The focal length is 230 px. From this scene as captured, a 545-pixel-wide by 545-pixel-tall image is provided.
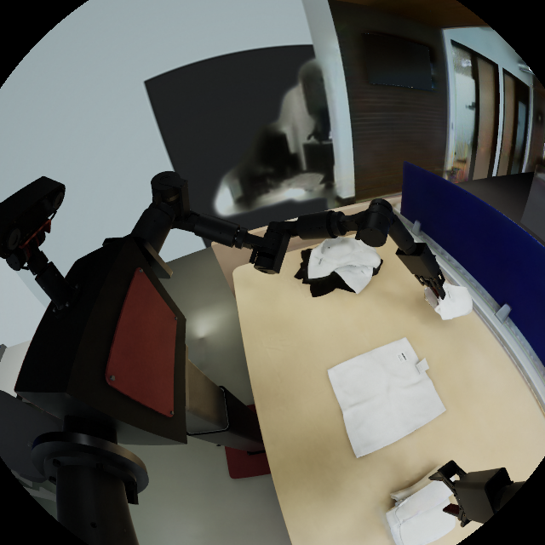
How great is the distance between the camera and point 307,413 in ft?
1.868

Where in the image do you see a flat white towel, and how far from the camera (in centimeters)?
(374, 393), 56.1 centimeters

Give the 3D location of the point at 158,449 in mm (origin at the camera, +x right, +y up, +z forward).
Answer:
(-776, -1207, 1076)

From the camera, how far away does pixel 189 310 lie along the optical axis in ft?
6.653

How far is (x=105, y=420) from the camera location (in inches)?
7.54

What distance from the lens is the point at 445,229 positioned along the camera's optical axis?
29.96 inches

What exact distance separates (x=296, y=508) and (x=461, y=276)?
1.010 meters

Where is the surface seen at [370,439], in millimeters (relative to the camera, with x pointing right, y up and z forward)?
(270, -459, 462)

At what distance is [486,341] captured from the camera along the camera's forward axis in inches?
21.33

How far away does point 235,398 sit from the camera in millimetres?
708

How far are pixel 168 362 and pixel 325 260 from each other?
708 millimetres

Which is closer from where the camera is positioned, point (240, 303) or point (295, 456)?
point (295, 456)

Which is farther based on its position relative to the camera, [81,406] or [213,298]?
[213,298]

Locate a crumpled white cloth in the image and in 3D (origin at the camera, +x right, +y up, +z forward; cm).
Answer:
(456, 296), at (60.0, -7.9, 56.4)

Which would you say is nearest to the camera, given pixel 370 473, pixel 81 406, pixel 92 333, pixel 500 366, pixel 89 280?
pixel 81 406

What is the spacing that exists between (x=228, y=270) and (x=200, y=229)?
2.276 feet

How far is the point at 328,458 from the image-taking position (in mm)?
454

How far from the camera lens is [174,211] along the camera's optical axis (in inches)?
23.11

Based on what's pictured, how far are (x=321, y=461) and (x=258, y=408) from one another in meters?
0.254
